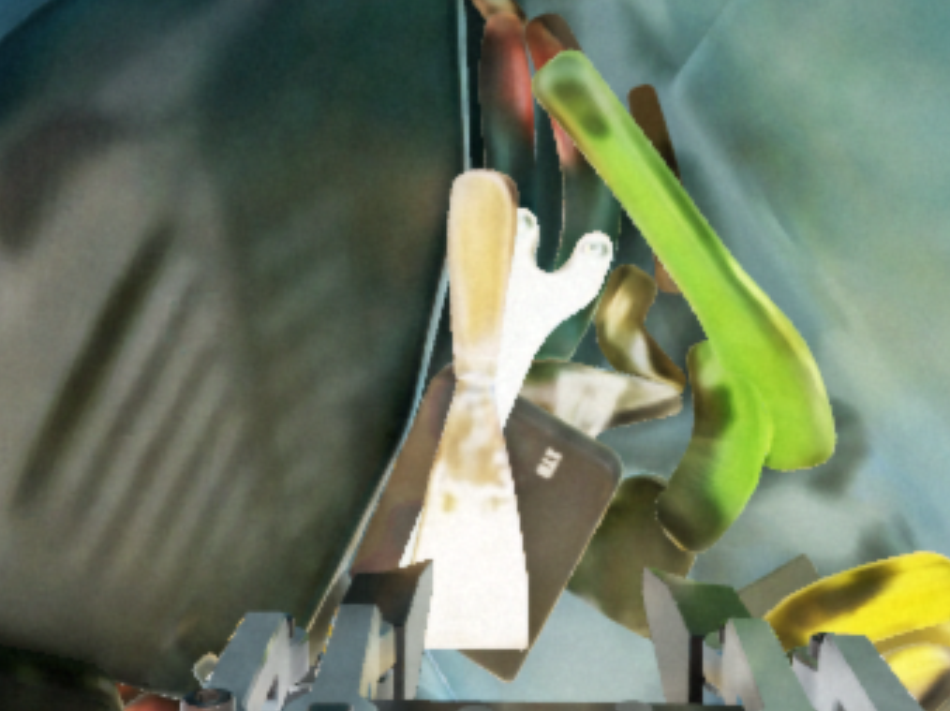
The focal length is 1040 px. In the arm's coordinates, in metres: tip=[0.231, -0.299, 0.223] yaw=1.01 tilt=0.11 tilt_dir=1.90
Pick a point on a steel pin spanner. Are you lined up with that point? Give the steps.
Steel pin spanner: at (588, 265)
Where the gripper would land: (498, 478)
Error right in the image ≈ 0.035 m
Error up in the image ≈ 0.081 m
Image right, in the arm's axes = (cos(yaw), sin(yaw)) = (cos(1.01), sin(1.01)) = (0.532, 0.847)
Image up, in the arm's axes = (-sin(yaw), cos(yaw)) = (-0.847, 0.532)
Move = error right × image right + error up × image up = 0.035 × (0.532, 0.847) + 0.081 × (-0.847, 0.532) = (-0.050, 0.073) m
Target = tip + move = (0.231, -0.299) + (-0.050, 0.073) = (0.181, -0.226) m
Distance to move = √((-0.050)² + 0.073²) = 0.088 m
Lined up (within 0.02 m)? 0.088 ≥ 0.02, so no
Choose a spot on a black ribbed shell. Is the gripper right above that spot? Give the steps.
Black ribbed shell: at (215, 130)
Where the gripper would land: (498, 478)
Error right in the image ≈ -0.087 m
Error up in the image ≈ 0.108 m
Image right, in the arm's axes = (cos(yaw), sin(yaw)) = (cos(1.01), sin(1.01)) = (0.532, 0.847)
Image up, in the arm's axes = (-sin(yaw), cos(yaw)) = (-0.847, 0.532)
Move = error right × image right + error up × image up = -0.087 × (0.532, 0.847) + 0.108 × (-0.847, 0.532) = (-0.138, -0.016) m
Target = tip + move = (0.231, -0.299) + (-0.138, -0.016) = (0.093, -0.315) m
Distance to move = √((-0.138)² + (-0.016)²) = 0.139 m
Lined up (within 0.02 m)? 0.139 ≥ 0.02, so no
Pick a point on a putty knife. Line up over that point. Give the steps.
Putty knife: at (484, 240)
Where the gripper would land: (498, 478)
Error right in the image ≈ -0.006 m
Error up in the image ≈ 0.089 m
Image right, in the arm's axes = (cos(yaw), sin(yaw)) = (cos(1.01), sin(1.01)) = (0.532, 0.847)
Image up, in the arm's axes = (-sin(yaw), cos(yaw)) = (-0.847, 0.532)
Move = error right × image right + error up × image up = -0.006 × (0.532, 0.847) + 0.089 × (-0.847, 0.532) = (-0.079, 0.042) m
Target = tip + move = (0.231, -0.299) + (-0.079, 0.042) = (0.152, -0.257) m
Distance to move = √((-0.079)² + 0.042²) = 0.089 m
Lined up to begin with (within 0.02 m)? 0.089 ≥ 0.02, so no
